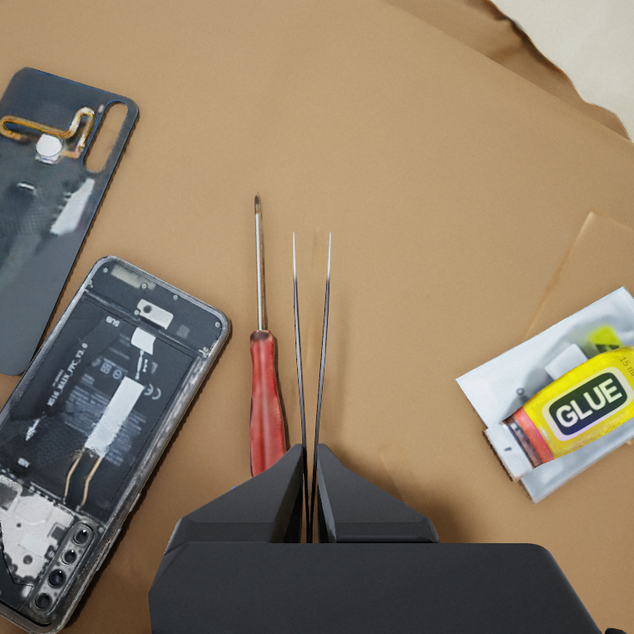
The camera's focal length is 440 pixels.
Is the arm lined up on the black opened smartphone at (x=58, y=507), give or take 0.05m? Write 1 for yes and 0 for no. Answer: 0
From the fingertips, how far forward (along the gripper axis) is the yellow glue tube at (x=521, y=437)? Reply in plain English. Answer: It's 0.042m.
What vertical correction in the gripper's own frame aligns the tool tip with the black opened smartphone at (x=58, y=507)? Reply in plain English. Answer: The gripper's vertical error to the black opened smartphone at (x=58, y=507), expressed in its own frame, is 0.043m down.
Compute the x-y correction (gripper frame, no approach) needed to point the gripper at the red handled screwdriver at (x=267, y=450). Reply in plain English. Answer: In gripper coordinates, pointing the fingers straight at the red handled screwdriver at (x=267, y=450) calls for a shift of 0.019m left and 0.017m down.
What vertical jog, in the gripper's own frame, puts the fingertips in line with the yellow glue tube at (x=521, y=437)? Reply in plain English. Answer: The up/down offset of the yellow glue tube at (x=521, y=437) from the tool axis, in the gripper frame, is 0.017m down.
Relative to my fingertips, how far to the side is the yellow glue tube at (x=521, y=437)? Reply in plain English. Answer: 0.097m right to line up with the yellow glue tube at (x=521, y=437).
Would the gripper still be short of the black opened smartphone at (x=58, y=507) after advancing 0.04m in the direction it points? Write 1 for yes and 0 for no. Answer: 0
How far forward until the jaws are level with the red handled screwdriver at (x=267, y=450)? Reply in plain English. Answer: 0.031m.
